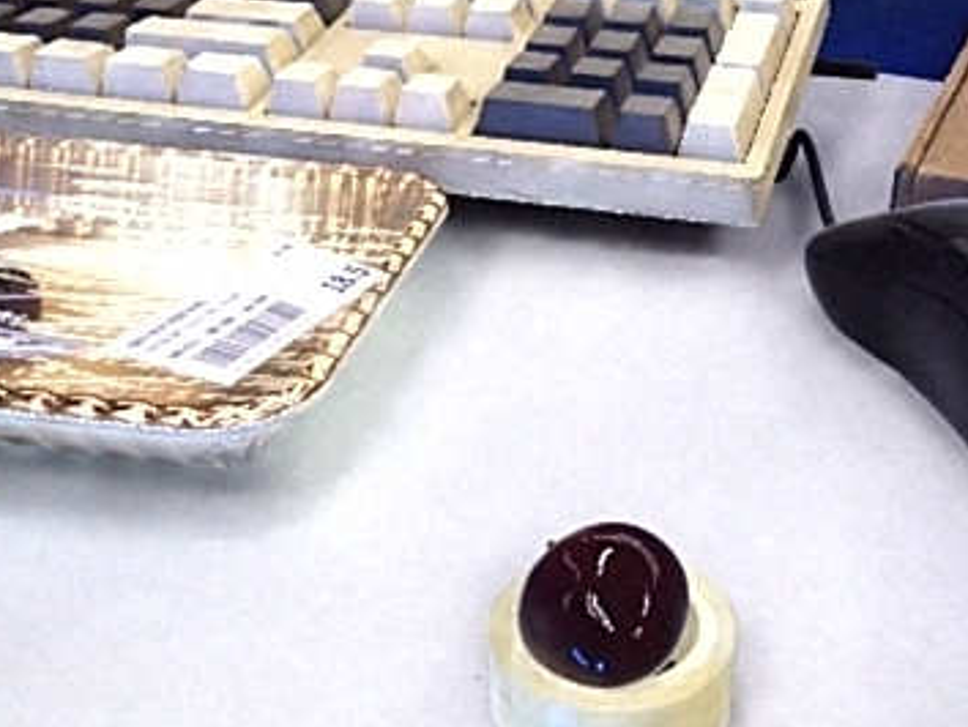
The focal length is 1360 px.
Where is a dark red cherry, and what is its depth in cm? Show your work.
Location: (589, 619)
Endpoints: (516, 605), (691, 605)
Span in pixels = 691 - 516 = 175 px
Actual span ≈ 2.8 cm
Distance from the camera = focal length · actual span / span in pixels = 1360 · 2.8 / 175 = 21.8 cm
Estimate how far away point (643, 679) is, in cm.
21.1
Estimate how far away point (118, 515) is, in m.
0.274
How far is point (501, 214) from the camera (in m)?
0.405
